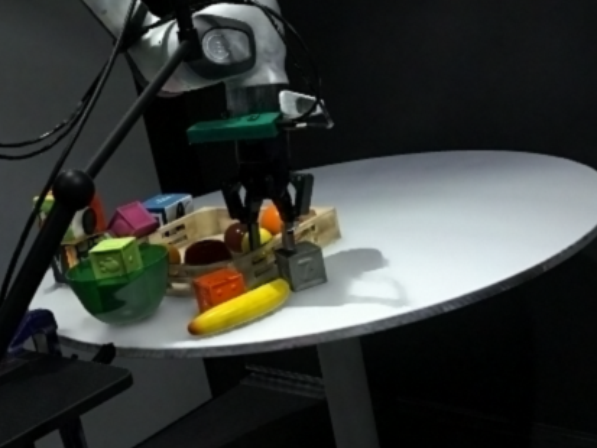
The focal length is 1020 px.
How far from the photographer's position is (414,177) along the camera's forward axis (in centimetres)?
200.2

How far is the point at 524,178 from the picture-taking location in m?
1.827

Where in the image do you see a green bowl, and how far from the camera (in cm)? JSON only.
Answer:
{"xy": [123, 298], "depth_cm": 144.3}

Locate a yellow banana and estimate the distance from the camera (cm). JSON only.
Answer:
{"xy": [246, 309], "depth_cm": 137.4}

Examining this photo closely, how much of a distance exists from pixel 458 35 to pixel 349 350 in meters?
0.795

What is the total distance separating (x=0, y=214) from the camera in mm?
2452

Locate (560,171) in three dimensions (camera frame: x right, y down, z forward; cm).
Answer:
(46.9, -9.5, 182.6)

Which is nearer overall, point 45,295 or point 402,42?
point 45,295

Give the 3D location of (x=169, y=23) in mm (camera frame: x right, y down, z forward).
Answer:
(-171, -266, 1354)

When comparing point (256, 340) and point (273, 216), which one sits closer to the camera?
point (256, 340)

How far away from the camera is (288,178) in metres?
1.401

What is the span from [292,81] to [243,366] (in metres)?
0.952

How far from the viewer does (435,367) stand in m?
2.586

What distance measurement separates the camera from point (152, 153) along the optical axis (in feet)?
9.200

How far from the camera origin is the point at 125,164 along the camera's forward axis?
2729 millimetres

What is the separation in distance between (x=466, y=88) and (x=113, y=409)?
1262mm

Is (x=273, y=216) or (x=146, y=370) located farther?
(x=146, y=370)

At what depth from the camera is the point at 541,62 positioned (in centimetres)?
210.2

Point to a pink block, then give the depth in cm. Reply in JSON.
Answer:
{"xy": [130, 223], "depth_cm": 171.4}

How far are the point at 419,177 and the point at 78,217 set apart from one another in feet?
2.237

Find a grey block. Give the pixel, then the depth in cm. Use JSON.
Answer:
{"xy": [294, 270], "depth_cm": 146.4}
